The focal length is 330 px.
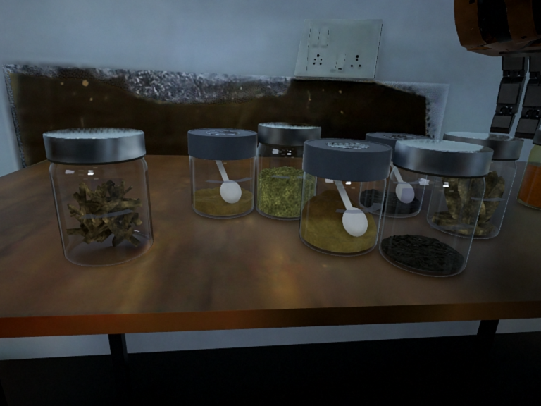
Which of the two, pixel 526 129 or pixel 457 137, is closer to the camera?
pixel 457 137

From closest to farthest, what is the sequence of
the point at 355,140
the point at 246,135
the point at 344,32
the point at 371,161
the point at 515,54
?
1. the point at 371,161
2. the point at 355,140
3. the point at 246,135
4. the point at 515,54
5. the point at 344,32

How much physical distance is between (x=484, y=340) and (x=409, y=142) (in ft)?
2.943

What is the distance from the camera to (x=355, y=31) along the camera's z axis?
89.2 cm

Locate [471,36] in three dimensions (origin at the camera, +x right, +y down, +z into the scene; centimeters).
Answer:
(17.6, -14.6, 29.1)

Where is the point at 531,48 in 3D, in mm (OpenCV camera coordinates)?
(326, -193, 415)

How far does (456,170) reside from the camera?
0.272 meters

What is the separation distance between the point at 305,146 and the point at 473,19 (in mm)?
175

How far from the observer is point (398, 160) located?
305 millimetres

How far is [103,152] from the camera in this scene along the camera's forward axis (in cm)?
27.1

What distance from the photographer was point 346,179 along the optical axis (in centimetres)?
30.7

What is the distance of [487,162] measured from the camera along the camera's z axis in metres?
0.277

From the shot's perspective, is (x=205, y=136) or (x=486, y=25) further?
(x=205, y=136)

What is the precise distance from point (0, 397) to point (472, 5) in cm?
63.8

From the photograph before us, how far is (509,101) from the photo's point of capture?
22.63 inches

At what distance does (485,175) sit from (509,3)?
13.2 centimetres

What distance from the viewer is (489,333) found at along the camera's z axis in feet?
3.029

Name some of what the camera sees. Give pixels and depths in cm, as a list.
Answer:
- silver lid jar (420, 232): 29.6 cm
- grey lid jar (337, 216): 32.2 cm
